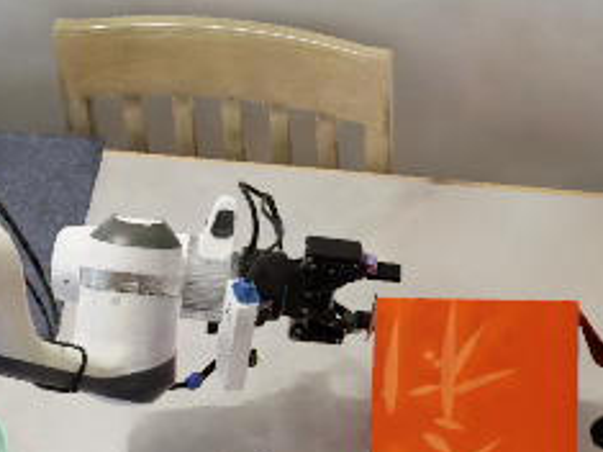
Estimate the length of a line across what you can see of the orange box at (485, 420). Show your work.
Real size ≈ 21.1 cm
Edge pixels: (370, 417), (577, 424)
Apparent size = √((577 - 370)² + (424 - 417)²) = 207 px
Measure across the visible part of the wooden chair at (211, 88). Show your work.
Real size ≈ 41.8 cm
Edge pixels: (59, 75), (392, 104)
Apparent size = √((392 - 59)² + (104 - 75)²) = 334 px
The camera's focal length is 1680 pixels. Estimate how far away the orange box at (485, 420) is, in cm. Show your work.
Depth = focal length · real size / apparent size = 1680 · 21.1 / 207 = 171.2 cm
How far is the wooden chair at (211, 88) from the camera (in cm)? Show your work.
Depth = focal length · real size / apparent size = 1680 · 41.8 / 334 = 210.3 cm
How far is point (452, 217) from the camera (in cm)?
206.7
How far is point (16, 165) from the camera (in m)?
2.095
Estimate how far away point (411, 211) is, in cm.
207.1
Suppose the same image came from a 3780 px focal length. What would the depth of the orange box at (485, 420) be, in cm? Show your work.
Depth = focal length · real size / apparent size = 3780 · 21.1 / 207 = 385.3 cm
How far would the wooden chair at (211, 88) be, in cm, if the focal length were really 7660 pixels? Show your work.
Depth = focal length · real size / apparent size = 7660 · 41.8 / 334 = 958.6 cm
